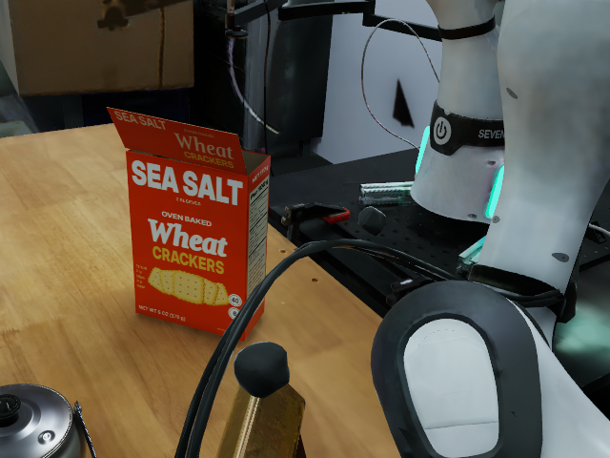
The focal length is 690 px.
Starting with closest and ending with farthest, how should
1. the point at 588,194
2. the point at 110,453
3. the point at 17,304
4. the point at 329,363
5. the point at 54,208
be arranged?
the point at 588,194 < the point at 110,453 < the point at 329,363 < the point at 17,304 < the point at 54,208

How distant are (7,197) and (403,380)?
2.740 ft

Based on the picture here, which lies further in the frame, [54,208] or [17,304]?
[54,208]

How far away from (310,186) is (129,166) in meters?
0.470

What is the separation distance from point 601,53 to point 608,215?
77.8 cm

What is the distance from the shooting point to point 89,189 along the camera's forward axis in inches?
41.73

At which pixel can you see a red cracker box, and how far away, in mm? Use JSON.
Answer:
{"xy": [209, 261], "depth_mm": 722}

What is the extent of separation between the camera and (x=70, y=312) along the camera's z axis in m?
0.782

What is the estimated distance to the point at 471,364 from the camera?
1.118ft

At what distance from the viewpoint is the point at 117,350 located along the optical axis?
729mm

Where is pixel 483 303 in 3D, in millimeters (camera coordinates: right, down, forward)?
(92, 39, 357)

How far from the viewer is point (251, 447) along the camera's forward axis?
1.142 ft

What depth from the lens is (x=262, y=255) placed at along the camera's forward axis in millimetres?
753

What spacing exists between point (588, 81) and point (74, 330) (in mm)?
581

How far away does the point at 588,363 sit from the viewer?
77.3 centimetres

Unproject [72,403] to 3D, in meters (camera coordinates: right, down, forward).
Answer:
(-0.221, 0.166, 0.657)

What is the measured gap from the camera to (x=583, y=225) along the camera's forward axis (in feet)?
1.520

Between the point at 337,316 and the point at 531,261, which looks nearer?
the point at 531,261
